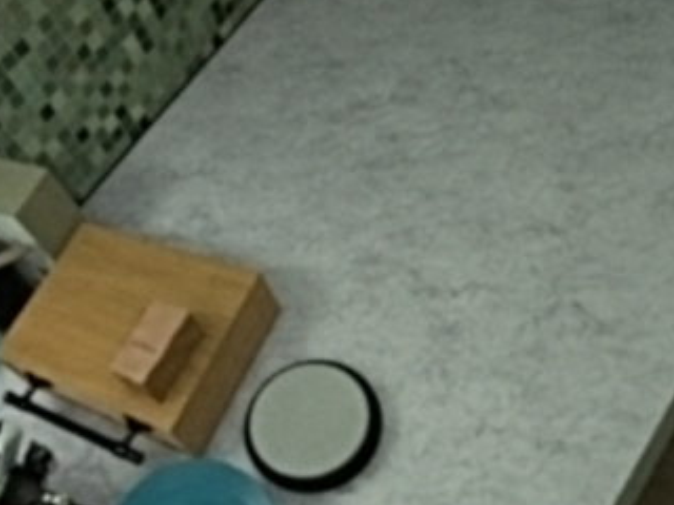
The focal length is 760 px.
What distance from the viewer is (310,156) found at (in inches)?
60.61

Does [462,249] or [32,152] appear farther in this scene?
[32,152]

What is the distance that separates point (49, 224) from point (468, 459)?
2.722 feet

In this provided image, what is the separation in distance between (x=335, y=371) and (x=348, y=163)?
478 millimetres

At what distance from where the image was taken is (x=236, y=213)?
1.50m

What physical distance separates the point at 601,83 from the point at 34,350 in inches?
44.21

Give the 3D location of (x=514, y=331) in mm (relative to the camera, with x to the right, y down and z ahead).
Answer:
(272, 126, 1219)

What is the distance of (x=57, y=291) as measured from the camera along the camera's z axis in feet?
4.32

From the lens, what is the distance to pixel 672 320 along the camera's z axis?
1175mm

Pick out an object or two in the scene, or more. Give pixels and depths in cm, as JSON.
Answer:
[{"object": "small brown box", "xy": [152, 369], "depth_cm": 108.8}, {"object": "wooden box", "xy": [38, 346], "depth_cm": 125.3}]

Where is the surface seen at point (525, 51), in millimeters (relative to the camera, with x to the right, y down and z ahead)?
(358, -386, 1565)

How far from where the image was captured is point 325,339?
1285 millimetres

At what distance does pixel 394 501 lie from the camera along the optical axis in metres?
1.10

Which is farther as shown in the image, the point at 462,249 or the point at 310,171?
the point at 310,171

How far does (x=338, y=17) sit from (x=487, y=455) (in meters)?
1.07

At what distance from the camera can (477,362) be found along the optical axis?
3.941 ft

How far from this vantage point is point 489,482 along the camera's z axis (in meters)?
1.09
